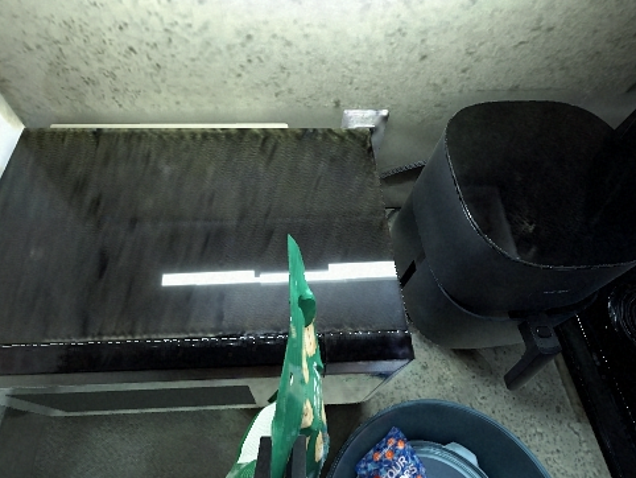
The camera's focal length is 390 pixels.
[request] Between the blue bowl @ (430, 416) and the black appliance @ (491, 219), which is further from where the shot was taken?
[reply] The blue bowl.
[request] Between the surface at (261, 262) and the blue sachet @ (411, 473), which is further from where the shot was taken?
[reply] The blue sachet @ (411, 473).
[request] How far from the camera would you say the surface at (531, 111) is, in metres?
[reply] 0.55 m.
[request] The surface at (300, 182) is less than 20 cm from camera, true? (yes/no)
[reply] No.
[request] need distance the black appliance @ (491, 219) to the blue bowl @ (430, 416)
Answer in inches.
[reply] 11 in.
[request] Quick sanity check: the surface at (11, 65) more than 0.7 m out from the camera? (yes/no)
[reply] No.
